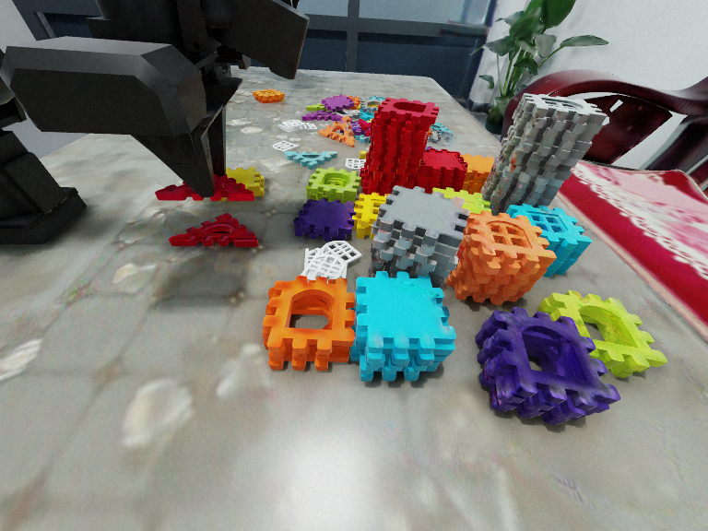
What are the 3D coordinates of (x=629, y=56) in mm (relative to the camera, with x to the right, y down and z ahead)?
(1162, -882, 1128)

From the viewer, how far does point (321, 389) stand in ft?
0.516

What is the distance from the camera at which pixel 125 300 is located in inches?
7.63

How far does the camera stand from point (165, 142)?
17.4 cm

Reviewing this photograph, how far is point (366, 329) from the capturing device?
14.8cm

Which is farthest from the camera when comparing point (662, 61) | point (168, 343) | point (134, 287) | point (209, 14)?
point (662, 61)

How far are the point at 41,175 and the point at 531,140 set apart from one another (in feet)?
1.314

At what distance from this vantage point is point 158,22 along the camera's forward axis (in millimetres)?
138

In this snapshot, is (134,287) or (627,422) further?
(134,287)

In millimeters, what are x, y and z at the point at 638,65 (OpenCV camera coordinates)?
(1161, -815, 1090)

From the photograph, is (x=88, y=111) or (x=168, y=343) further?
(x=168, y=343)

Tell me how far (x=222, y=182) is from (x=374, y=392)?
0.204m

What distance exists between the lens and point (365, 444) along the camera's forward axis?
13.9cm

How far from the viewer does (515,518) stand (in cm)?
12.2

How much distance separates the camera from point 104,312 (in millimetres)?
185

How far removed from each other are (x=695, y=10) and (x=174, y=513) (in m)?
1.778

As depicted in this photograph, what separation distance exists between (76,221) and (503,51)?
6.529 ft

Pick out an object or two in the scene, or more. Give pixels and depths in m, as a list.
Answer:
- orange frame tile (336, 358): 0.165 m
- gray block (422, 218): 0.165 m
